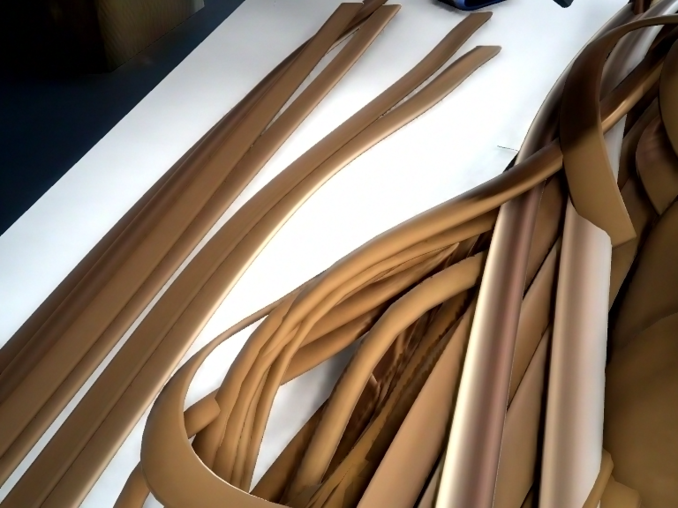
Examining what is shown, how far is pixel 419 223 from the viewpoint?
51.0cm

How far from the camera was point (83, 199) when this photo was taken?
29.56 inches

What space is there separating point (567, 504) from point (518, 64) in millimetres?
549

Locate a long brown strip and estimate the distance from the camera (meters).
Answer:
[515,175], 0.517 meters

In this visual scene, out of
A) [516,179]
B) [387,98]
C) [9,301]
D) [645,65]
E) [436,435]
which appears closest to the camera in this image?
[436,435]

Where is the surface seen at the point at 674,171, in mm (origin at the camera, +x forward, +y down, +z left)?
(496, -32, -129)

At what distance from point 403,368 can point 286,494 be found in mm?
69

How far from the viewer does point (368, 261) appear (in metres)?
0.503

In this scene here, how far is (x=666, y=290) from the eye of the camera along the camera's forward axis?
43.6 cm

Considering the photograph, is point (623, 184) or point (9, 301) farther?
point (9, 301)

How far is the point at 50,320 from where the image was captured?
629mm

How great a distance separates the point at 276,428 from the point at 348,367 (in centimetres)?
8.2

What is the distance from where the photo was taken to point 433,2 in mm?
1001

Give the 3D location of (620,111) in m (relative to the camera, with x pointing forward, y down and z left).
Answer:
(0.538, -0.059, -0.117)

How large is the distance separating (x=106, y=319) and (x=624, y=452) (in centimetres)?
30.9

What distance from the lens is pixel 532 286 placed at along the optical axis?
1.544 ft

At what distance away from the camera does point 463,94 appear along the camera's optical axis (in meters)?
0.848

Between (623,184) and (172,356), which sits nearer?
(623,184)
